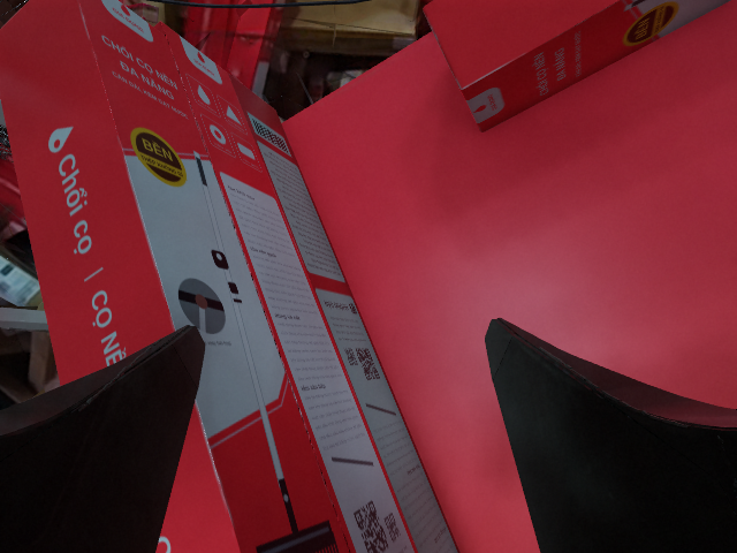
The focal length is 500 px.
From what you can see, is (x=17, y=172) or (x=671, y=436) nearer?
(x=671, y=436)

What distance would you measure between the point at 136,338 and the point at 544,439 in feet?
0.651

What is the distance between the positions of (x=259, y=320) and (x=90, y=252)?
9.7 centimetres

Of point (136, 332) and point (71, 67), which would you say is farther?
point (71, 67)

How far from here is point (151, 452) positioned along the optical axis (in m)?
0.115

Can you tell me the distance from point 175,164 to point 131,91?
0.162ft

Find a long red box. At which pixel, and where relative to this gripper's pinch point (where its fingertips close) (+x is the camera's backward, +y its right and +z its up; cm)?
(366,525), offset (-14.5, 0.6, -13.4)

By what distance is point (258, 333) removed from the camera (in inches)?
11.42

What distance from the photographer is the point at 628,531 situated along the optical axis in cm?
8.1

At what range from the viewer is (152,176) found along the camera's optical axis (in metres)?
0.274

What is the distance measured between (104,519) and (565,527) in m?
0.092

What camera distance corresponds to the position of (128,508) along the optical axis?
0.105 metres

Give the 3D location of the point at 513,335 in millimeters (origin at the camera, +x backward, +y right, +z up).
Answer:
(-128, 37, -15)

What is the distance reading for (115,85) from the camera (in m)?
0.285

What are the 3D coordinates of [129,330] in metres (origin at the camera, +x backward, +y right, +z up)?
(-0.242, -0.116, -0.026)

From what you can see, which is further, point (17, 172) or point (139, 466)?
point (17, 172)

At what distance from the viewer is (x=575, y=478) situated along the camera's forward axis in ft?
0.322

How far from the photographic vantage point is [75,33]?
0.292m
